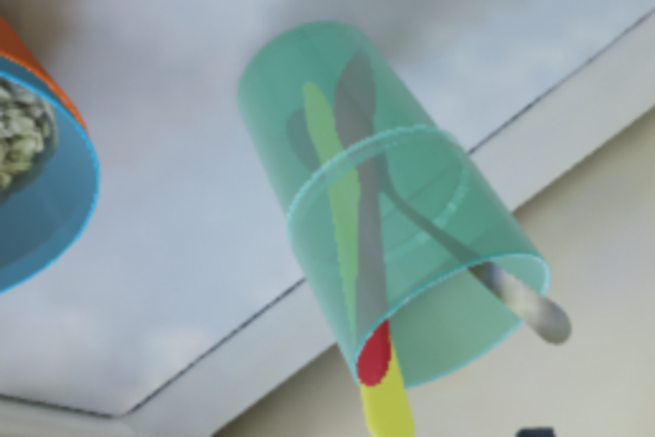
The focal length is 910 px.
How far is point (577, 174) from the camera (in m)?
0.66
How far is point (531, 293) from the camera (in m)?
0.36
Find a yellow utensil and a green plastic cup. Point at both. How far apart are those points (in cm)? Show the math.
Yellow utensil: at (389, 428), depth: about 33.1 cm
Green plastic cup: at (338, 196), depth: about 32.9 cm
Difference across the image: about 8.6 cm
Depth difference = 33.1 - 32.9 = 0.2 cm
Straight-line distance = sqrt(difference across the image^2 + depth difference^2) = sqrt(8.6^2 + 0.2^2) = 8.6 cm
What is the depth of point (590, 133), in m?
0.57
